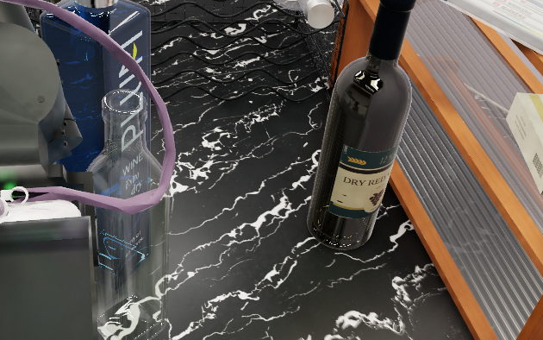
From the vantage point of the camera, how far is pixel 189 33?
1050 millimetres

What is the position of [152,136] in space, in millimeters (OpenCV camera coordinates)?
(-140, -39, 876)

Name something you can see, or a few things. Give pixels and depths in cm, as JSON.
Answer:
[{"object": "black wire wine rack", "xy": [304, 36], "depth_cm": 103.6}, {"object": "dark wine bottle", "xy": [352, 185], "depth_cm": 70.8}]

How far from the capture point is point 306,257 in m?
0.763

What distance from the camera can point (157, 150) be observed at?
0.859 m

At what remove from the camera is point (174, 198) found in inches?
31.67

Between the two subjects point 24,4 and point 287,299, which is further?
point 287,299

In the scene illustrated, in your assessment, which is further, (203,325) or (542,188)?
(203,325)

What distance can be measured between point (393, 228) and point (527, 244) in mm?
226

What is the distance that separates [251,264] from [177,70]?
1.126 feet

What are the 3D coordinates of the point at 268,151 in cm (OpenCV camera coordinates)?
(-0.3, -2.2, 88.1)

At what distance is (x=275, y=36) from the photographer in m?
1.072

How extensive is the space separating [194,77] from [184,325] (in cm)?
39.5

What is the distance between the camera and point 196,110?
92.2 cm

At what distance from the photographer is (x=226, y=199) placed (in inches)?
31.98

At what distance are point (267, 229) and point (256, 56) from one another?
0.329m

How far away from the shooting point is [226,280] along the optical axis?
28.71 inches

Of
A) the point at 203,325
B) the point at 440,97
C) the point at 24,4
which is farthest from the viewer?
the point at 440,97
